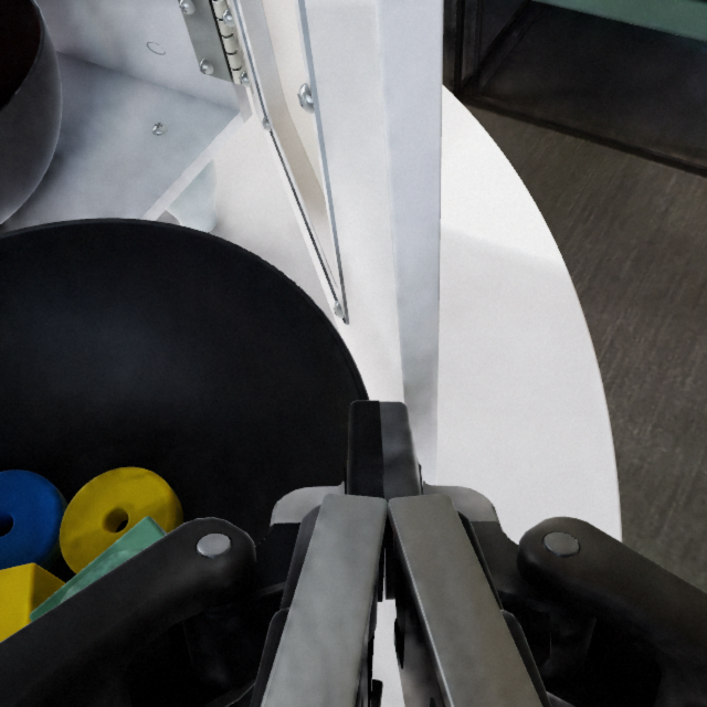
I'd like the distance from the camera to point (228, 282).
A) 10.3 cm B) 20.2 cm
B
What's the depth to point (328, 524)?
A) 9.7 cm B) 5.1 cm
A
Determine the distance from point (328, 524) to point (370, 556).
0.9 cm.
Pick the farther one: point (21, 474) or point (370, 556).
A) point (21, 474) B) point (370, 556)
A
Of point (286, 546) and point (325, 155), which has the smaller depth?
A) point (286, 546) B) point (325, 155)
A
What's the distance from my viewpoint to point (56, 514)?
A) 43.1 cm B) 10.2 cm C) 21.0 cm D) 88.4 cm
C
Checking: how far is point (286, 546) from point (228, 282)?
A) 10.9 cm B) 108.2 cm C) 23.4 cm D) 50.3 cm
A
Say how far point (325, 155) is from point (56, 514).
A) 3.3 cm B) 13.5 cm C) 5.3 cm D) 8.4 cm
B
